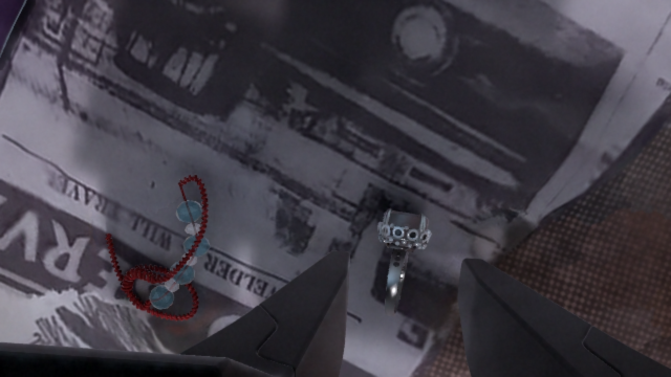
**Along the gripper's forward direction, how far do the fingertips have left to the silver ring @ (402, 230) (m)? A rough figure will do.**
0.03

**In gripper-forward terms, how far away is the surface at (647, 302) from the tips (m)? A rough figure will do.**
0.04

**Q: lateral offset of the red cord bracelet @ (166, 291) from the end effector's fingertips. Give it in m. A rough figure will do.**
left: 0.07

**Which way to the surface at (647, 302) from the tool tip, left or right?**
right

**Suppose you drive the end effector forward by 0.053 m. Would you still come up short of the red cord bracelet @ (166, 291)? (yes/no)**
No.

**How much lateral travel brings the tool tip in line with the surface at (602, 215) (m)? A rough figure will do.**
right: 0.06

**Still short of the surface at (253, 216) after the jaws advance 0.07 m straight ahead? (yes/no)**
No.

**Before grasping, in my camera's picture, do I need to go up or down to point straight at the red cord bracelet @ (166, 291)?**
down

